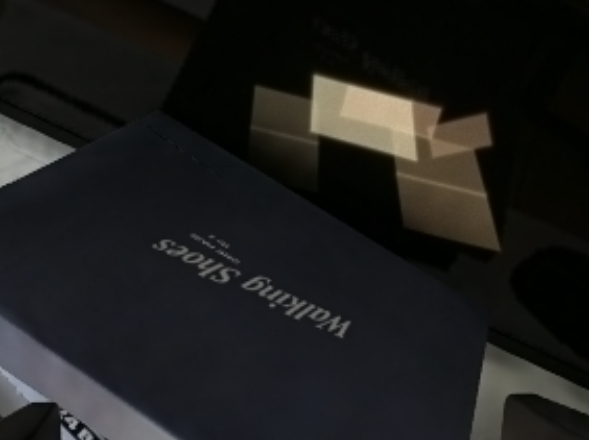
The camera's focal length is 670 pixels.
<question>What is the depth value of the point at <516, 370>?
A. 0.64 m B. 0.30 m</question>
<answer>A</answer>
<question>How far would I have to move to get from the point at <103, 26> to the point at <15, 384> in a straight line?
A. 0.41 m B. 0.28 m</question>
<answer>B</answer>
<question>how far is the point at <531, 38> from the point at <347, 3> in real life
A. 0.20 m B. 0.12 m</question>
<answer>B</answer>
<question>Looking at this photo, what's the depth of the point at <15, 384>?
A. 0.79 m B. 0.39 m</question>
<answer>B</answer>
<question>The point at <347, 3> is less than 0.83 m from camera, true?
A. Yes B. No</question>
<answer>A</answer>
